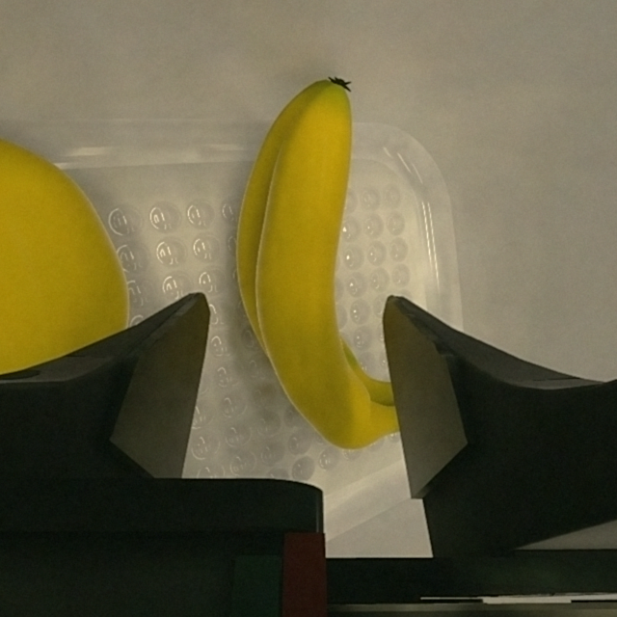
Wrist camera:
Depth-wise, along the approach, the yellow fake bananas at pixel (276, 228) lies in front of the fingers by 1.0 inches.
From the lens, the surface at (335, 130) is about 5.9 inches away.
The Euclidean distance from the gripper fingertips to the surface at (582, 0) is 5.8 inches.
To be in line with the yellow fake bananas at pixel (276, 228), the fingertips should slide 0.3 inches to the left.
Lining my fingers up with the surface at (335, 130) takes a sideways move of 0.5 inches to the right.
